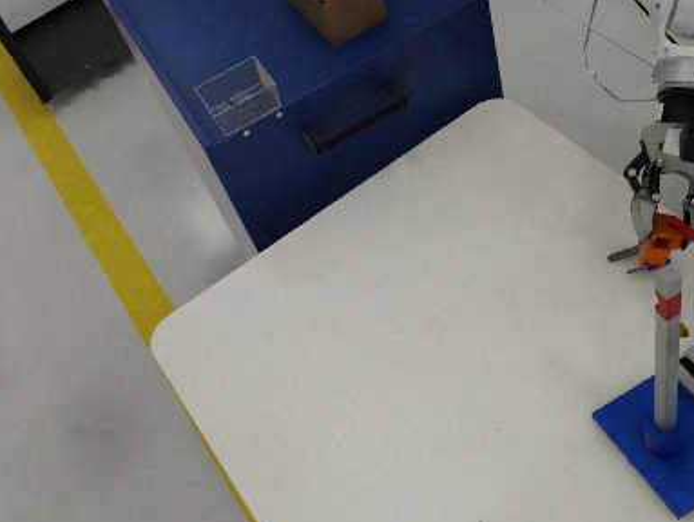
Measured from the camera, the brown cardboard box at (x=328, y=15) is 1143 millimeters away.
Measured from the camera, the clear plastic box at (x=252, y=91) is 1167 millimeters away.
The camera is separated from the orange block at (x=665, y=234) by 900 millimeters.
